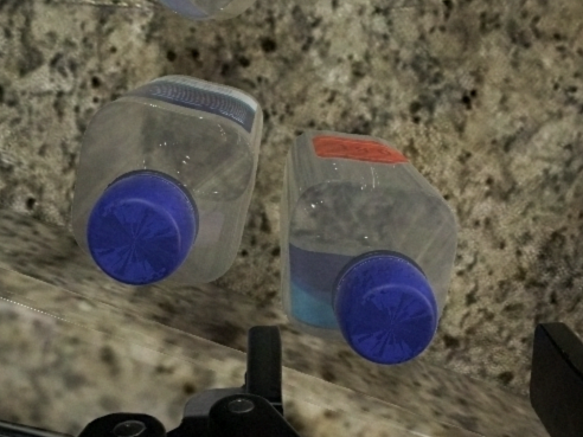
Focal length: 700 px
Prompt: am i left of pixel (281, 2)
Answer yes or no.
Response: no

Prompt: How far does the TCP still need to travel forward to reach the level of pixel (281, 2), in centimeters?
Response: approximately 21.4 centimeters

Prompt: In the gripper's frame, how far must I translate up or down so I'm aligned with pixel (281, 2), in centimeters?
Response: 9.1 centimeters up

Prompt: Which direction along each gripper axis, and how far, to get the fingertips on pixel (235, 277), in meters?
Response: 0.055 meters left, 0.055 meters down and 0.217 meters forward

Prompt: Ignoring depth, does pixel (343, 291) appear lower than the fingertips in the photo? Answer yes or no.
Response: no

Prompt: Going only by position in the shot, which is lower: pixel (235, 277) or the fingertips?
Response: the fingertips

